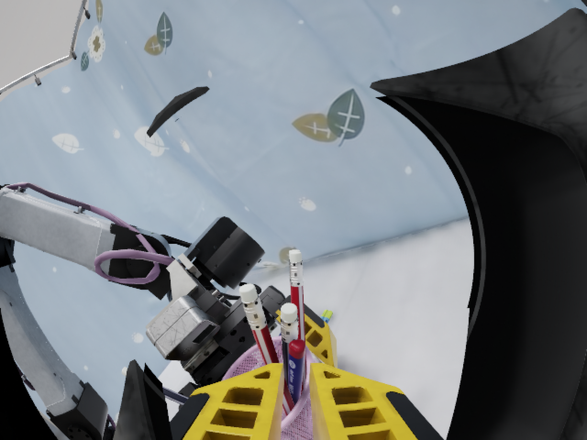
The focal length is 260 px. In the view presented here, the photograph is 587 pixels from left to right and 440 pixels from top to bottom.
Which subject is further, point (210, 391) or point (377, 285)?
point (377, 285)

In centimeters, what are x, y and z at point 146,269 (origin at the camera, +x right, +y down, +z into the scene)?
(-14.5, 4.9, 22.5)

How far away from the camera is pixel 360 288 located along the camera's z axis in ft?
1.061

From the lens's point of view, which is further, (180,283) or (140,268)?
(140,268)

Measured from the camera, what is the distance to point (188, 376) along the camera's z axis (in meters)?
0.385

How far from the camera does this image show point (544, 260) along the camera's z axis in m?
0.013

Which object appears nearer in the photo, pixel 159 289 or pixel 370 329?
pixel 159 289

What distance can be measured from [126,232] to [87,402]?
252mm

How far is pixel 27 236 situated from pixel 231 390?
11.38 inches

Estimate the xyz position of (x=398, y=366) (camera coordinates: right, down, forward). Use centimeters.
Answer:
(9.4, 13.2, 19.5)

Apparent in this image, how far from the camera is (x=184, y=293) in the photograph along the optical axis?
165 mm

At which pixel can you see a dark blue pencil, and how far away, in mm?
[294,383], 110 mm

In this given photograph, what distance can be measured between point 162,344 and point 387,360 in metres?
0.192

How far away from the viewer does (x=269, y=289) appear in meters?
0.217

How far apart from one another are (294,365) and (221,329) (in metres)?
0.120

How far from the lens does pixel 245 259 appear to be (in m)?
0.281

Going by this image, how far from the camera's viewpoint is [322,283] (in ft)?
1.282

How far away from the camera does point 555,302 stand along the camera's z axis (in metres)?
0.012

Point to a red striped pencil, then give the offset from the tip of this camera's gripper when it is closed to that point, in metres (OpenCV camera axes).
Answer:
[249, 297], offset (-0.018, -0.031, 0.003)
